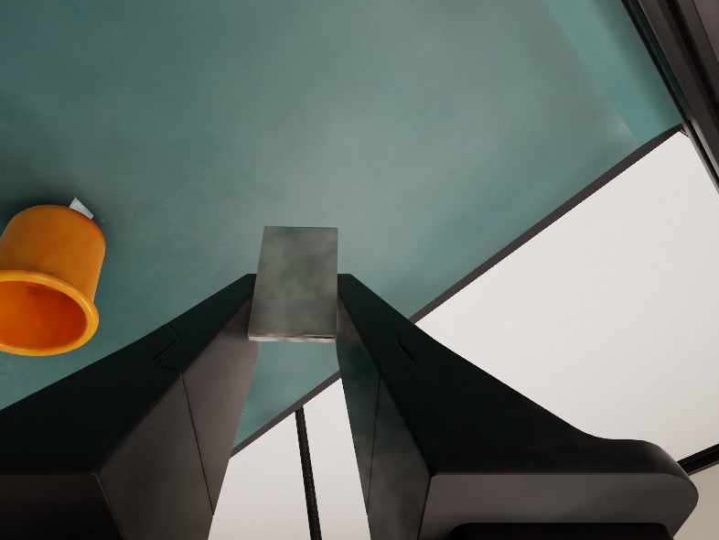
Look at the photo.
With respect to the gripper tips, the lateral displacement of the orange cup @ (42, 256) is 12.5 cm left.
The gripper's remaining advance to be level with the orange cup @ (42, 256) is 8.4 cm.
